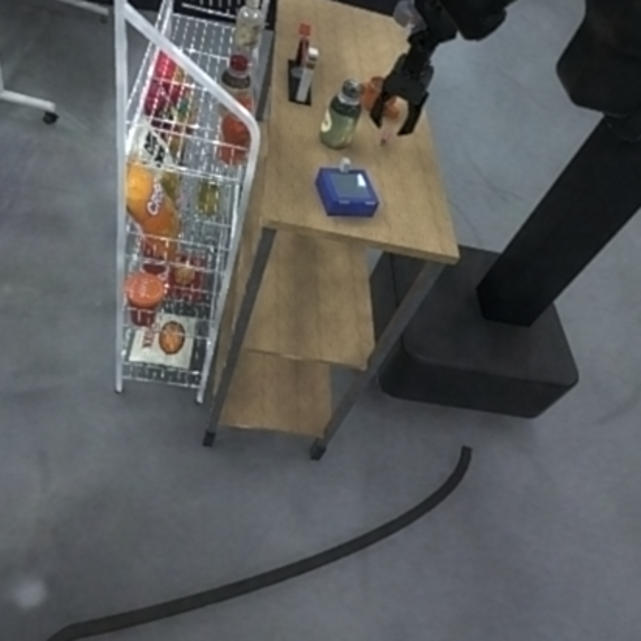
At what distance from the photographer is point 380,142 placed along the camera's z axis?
1.262 metres

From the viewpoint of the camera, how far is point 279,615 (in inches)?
58.09

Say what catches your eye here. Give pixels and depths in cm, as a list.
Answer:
- bottle (335, 120): 114.3 cm

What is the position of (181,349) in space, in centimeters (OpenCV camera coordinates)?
(-43.7, 9.0, 177.0)

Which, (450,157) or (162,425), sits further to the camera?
(450,157)

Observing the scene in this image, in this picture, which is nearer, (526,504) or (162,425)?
(162,425)

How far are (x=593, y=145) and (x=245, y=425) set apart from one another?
3.923 feet

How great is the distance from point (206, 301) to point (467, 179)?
1.671 m

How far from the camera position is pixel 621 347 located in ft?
8.300

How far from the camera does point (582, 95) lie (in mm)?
1298

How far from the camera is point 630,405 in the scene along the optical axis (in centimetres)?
232.6

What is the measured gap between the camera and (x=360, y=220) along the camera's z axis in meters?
1.076

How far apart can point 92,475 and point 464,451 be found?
1174 mm

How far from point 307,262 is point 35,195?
1.226 meters

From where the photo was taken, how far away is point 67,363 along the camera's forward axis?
1.735 metres

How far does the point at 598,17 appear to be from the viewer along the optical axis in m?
1.236

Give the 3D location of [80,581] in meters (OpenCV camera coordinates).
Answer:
(-0.597, 0.647, 1.388)

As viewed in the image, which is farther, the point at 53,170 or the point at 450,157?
the point at 450,157
